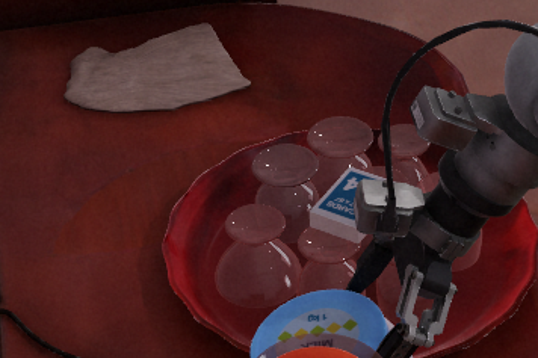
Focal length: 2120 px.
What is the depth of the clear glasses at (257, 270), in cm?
205.8
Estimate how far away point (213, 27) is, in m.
2.423
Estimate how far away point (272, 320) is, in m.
1.780
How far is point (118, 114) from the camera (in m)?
2.303
